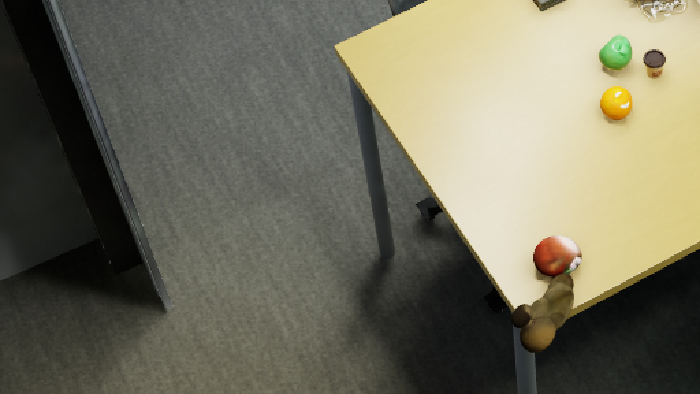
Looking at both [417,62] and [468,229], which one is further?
[417,62]

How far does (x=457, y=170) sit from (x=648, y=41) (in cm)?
56.8

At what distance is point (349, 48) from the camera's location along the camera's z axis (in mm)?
4392

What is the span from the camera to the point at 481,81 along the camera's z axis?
429.4 cm

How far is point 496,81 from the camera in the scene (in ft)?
14.071

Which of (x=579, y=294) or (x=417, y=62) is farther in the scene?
(x=417, y=62)

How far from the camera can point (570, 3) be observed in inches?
173.01

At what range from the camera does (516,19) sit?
14.386 feet

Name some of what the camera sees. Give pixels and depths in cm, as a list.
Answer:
- brown toy (550, 316): 386.2 cm
- green fruit (615, 59): 421.2 cm
- orange fruit (615, 97): 415.2 cm

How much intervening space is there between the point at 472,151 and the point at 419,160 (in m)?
0.124

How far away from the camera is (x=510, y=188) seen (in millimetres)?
4118

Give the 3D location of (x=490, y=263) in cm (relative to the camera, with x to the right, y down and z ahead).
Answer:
(30.7, 14.5, 401.4)

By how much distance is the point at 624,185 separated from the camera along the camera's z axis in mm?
4089

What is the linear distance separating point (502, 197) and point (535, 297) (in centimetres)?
27.0

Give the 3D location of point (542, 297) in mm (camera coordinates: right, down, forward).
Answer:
(409, 214, 3909)

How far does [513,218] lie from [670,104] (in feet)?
1.538

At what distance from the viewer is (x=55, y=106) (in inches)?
176.97
